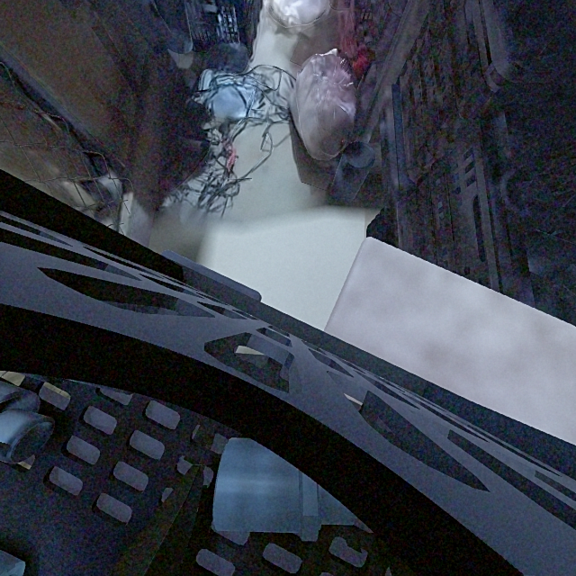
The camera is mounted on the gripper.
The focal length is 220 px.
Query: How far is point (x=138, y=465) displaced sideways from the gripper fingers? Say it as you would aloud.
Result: Left by eight centimetres
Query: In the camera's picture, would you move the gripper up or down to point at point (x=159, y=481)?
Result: Down
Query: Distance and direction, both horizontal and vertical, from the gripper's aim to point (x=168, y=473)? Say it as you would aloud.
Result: Left by six centimetres; down by two centimetres
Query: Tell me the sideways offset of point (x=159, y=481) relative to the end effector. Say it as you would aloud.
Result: Left by six centimetres
